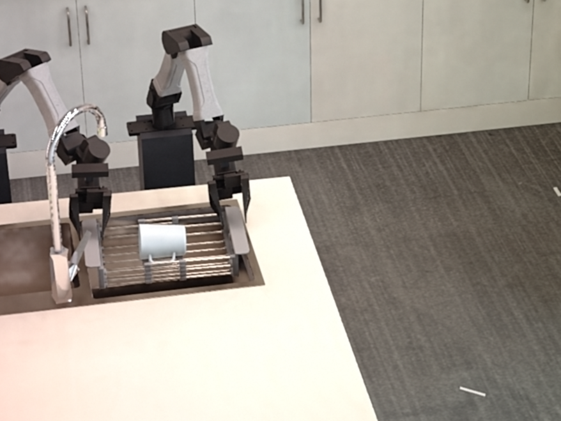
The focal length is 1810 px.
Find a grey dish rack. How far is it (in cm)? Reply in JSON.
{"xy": [92, 253], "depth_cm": 442.3}
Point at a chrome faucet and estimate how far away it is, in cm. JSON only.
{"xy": [61, 271], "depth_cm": 420.2}
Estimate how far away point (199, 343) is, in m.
4.08
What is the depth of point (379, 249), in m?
5.91
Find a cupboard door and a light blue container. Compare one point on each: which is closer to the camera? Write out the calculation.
Cupboard door: pixel (364, 1), depth ~ 627.3 cm
Light blue container: pixel (174, 240), depth ~ 448.8 cm
Compare the depths: 448.8 < 627.3
Closer to the camera: light blue container
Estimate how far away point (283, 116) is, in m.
6.44
